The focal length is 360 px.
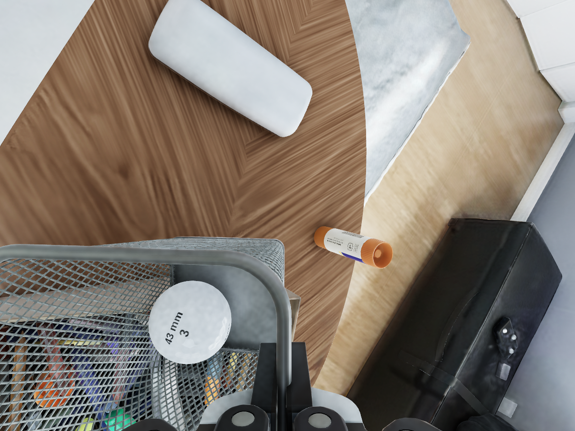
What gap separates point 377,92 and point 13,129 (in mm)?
968

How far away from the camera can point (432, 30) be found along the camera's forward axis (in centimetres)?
118.5

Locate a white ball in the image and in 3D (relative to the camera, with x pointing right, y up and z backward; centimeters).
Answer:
(195,328), at (-4.4, -5.4, -17.1)

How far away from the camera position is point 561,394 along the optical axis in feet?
5.08

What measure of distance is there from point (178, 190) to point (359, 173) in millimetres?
220

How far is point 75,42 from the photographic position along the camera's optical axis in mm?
290

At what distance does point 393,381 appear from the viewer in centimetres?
159.1

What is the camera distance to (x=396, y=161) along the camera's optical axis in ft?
5.78

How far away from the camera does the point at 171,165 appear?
0.34m

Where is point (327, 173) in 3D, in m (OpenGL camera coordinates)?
(0.047, 0.049, -0.421)

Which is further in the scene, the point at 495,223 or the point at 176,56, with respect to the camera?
the point at 495,223

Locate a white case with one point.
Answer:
(282,92)

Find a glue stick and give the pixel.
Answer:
(362,253)

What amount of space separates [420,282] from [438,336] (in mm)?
315

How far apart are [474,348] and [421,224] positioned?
65.8 cm

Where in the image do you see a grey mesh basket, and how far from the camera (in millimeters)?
(253, 265), 95 millimeters

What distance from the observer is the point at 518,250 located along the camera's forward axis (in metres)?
1.59

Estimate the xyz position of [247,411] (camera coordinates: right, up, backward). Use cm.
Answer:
(-0.9, -4.6, -8.3)

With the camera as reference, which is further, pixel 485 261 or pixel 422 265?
pixel 422 265

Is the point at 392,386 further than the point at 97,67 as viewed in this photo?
Yes

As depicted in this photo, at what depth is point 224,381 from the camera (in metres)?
0.34
